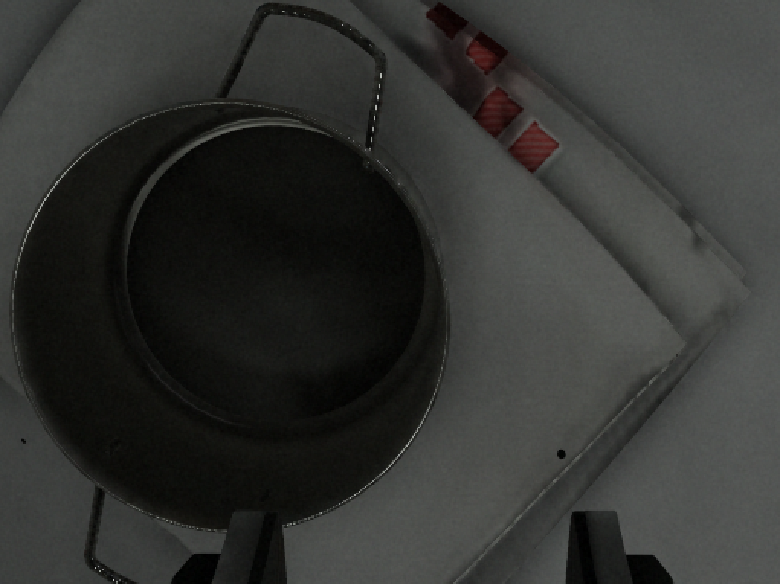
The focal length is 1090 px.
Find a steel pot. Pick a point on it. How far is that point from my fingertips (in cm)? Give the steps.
Where the fingertips would meet: pixel (424, 546), depth ~ 17.1 cm
Steel pot: pixel (226, 281), depth ~ 29.0 cm
Ahead = object depth - fingertip depth = 29.0 - 17.1 = 11.9 cm
Right of the fingertips ~ -5.4 cm
Down from the fingertips ~ -3.5 cm
Distance = sqrt(ahead**2 + right**2 + down**2) = sqrt(11.9**2 + (-5.4)**2 + (-3.5)**2) = 13.5 cm
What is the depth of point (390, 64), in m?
0.279
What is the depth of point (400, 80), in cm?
28.0
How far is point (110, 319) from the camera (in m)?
0.286
